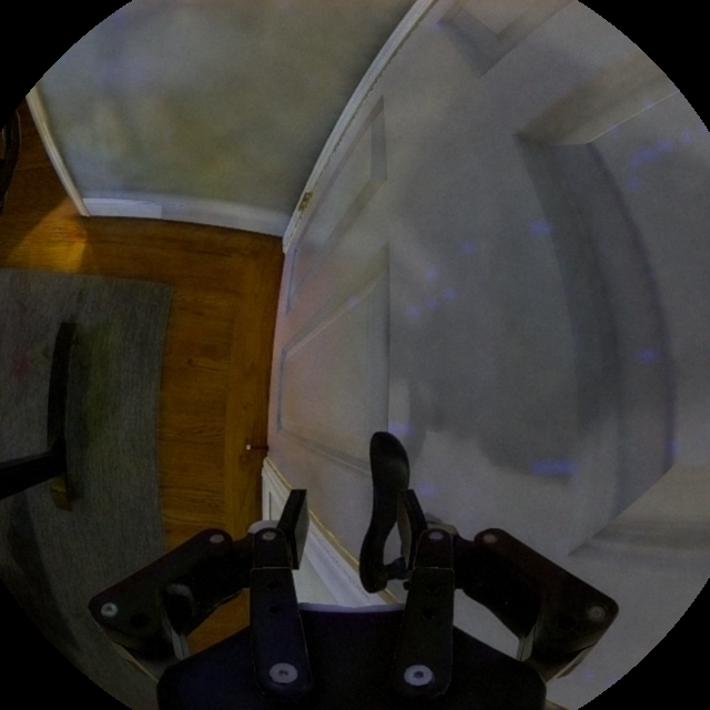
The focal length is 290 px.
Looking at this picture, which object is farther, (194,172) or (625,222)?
(194,172)

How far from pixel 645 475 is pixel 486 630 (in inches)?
5.24

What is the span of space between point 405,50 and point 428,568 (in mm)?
636

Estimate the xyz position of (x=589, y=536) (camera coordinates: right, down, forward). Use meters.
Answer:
(0.109, 0.085, 0.084)

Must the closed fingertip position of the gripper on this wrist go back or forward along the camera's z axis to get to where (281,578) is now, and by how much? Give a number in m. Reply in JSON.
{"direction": "back", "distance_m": 0.071}

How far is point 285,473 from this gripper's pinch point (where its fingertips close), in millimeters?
579

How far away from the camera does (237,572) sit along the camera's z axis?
0.248 feet

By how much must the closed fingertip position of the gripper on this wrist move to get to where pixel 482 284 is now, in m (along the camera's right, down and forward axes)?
(0.082, -0.120, 0.039)

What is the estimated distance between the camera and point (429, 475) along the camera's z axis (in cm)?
19.2

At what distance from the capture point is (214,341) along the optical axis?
3.164 ft

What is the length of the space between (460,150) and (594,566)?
29.1cm

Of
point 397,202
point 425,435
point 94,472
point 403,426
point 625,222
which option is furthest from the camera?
point 94,472

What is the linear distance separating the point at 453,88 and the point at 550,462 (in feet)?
1.093

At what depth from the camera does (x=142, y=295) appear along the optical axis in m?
0.858

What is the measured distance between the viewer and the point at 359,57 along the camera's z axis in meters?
0.389

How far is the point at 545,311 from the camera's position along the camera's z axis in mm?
125

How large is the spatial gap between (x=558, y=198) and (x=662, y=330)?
0.095 m

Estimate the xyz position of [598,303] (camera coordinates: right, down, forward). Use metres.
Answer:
(0.118, -0.025, 0.103)

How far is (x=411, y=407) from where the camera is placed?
226 mm

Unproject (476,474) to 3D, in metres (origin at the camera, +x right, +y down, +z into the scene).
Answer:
(0.073, 0.072, 0.154)

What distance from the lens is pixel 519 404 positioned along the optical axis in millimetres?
135

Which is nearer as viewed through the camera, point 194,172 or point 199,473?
point 194,172

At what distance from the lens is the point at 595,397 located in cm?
9.9

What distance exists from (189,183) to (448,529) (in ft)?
3.678

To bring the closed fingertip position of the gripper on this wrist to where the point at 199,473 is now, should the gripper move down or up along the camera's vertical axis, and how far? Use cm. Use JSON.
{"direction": "down", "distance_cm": 34.1}

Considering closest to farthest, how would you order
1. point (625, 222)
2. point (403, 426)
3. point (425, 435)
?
point (625, 222), point (425, 435), point (403, 426)
